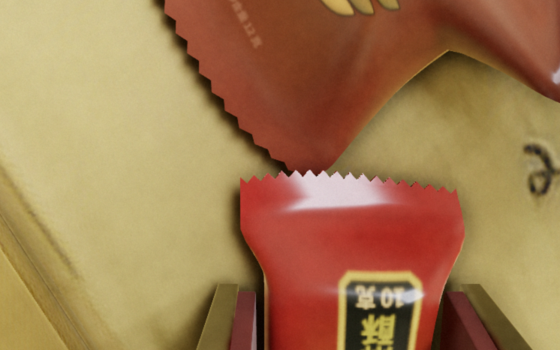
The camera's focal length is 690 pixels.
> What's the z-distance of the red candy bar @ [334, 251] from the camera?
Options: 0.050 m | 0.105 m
0.105 m
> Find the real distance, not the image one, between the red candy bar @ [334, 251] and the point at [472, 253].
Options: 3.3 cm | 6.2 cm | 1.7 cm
3.3 cm
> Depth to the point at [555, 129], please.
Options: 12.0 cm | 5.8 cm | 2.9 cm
12.0 cm
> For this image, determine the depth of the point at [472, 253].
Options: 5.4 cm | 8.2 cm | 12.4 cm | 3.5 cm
12.4 cm
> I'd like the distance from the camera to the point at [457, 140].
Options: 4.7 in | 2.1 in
4.7 in
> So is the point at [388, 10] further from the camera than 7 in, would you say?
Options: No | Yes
No
